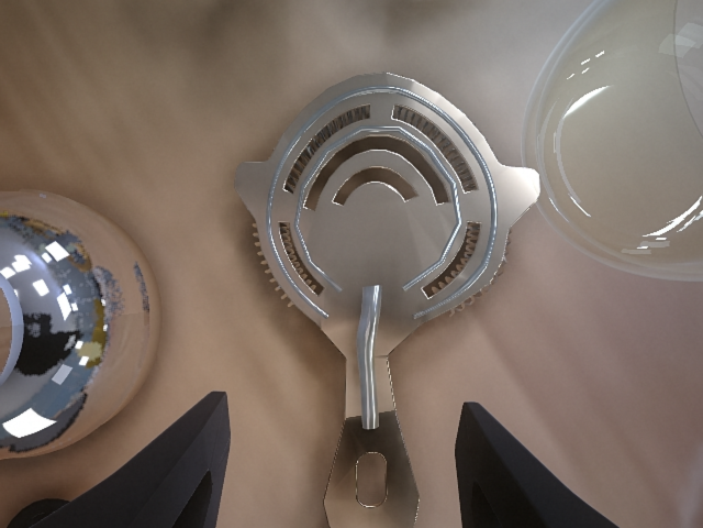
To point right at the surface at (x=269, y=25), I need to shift 0.030 m to the left and 0.064 m up.
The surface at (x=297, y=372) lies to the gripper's left.
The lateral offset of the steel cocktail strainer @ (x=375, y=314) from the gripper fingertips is 0.008 m to the right.
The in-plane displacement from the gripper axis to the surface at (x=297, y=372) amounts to 0.019 m to the left and 0.043 m down.
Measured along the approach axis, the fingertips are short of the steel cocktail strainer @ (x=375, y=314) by 0.053 m.
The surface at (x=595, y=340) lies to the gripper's right.
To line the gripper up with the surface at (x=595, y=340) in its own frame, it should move 0.088 m to the right and 0.034 m down.
